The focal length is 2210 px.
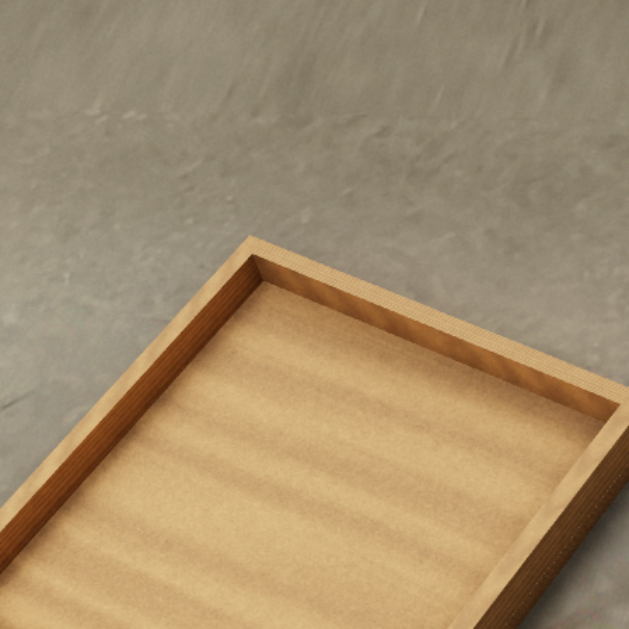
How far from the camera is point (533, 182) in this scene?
94.0 cm

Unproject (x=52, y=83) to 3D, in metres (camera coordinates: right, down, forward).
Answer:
(-0.127, -0.112, 1.073)

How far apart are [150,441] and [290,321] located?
0.256 ft

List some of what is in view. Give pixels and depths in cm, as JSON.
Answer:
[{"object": "wooden tray", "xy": [548, 530], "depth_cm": 78.6}]

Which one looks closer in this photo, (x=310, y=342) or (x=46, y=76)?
(x=310, y=342)

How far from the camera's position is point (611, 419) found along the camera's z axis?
81.2 centimetres

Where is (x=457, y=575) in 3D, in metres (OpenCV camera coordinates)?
(0.052, 0.095, 0.805)

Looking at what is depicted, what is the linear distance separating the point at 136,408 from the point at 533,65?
0.806 ft

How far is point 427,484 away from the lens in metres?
0.84

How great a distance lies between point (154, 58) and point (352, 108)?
4.60 inches

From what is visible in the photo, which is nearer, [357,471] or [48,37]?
[357,471]

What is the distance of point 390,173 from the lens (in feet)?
3.17

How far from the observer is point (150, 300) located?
955mm

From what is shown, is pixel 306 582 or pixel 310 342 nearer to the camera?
pixel 306 582

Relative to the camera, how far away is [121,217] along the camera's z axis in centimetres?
99.5

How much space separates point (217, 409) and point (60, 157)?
19.9cm

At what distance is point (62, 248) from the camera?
0.99 m

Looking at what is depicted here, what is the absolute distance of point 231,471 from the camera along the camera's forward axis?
2.844 feet
